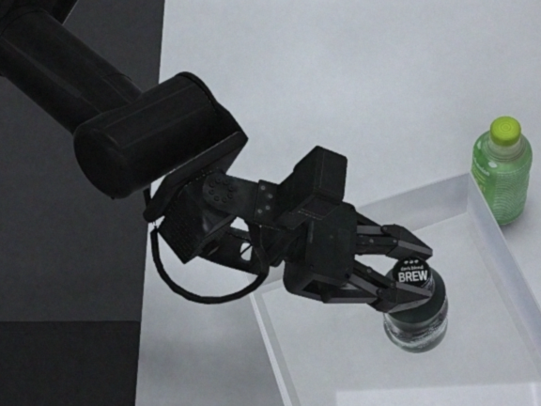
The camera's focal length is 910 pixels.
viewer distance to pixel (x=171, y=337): 3 ft
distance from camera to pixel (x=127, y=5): 8 ft
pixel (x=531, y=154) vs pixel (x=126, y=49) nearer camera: pixel (x=531, y=154)
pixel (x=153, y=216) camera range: 3 ft
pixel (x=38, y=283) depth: 7 ft
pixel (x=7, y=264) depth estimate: 7 ft
